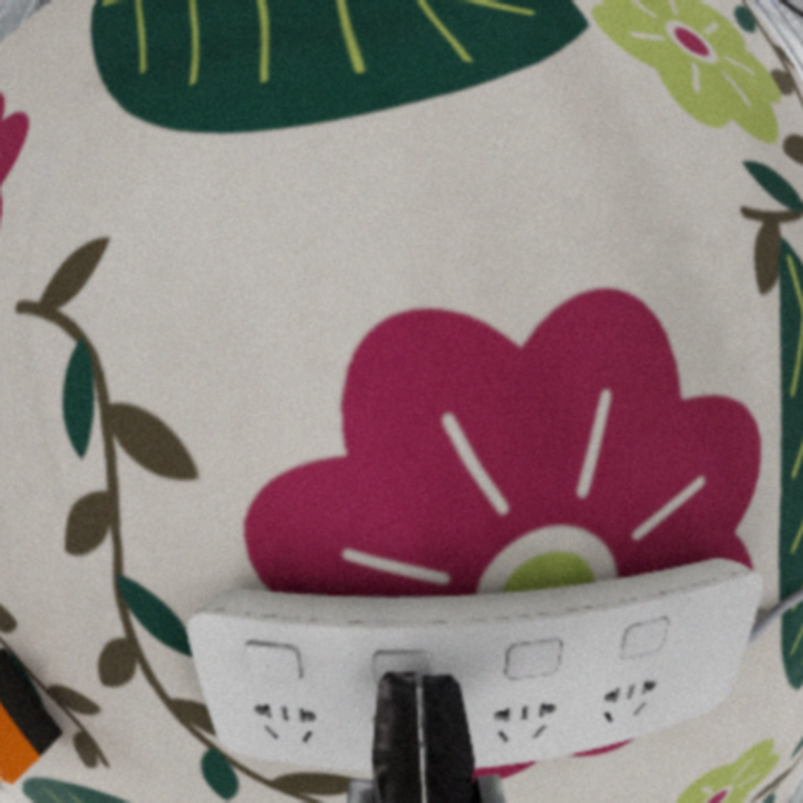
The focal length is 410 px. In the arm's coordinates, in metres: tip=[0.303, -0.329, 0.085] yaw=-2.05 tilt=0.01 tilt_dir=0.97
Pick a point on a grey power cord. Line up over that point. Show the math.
Grey power cord: at (758, 630)
Going straight down, the gripper lands at: (420, 684)
Error right in the image: about 0.164 m
Error up in the image: about -0.022 m, after correcting for the viewing angle (in raw pixels, the point is above the landing spot)
Image right, in the arm's axes = (cos(yaw), sin(yaw)) = (cos(-2.05), sin(-2.05)) = (-0.461, -0.887)
Image up, in the arm's axes = (-sin(yaw), cos(yaw)) = (0.887, -0.461)
Move = error right * image right + error up * image up = 0.164 * (-0.461, -0.887) + (-0.022) * (0.887, -0.461) = (-0.095, -0.135) m
Goal = tip + move = (0.303, -0.329) + (-0.095, -0.135) = (0.208, -0.464) m
Length of the move = sqrt((-0.095)^2 + (-0.135)^2) = 0.165 m
Already lined up (within 0.02 m)? 0.165 >= 0.02, so no
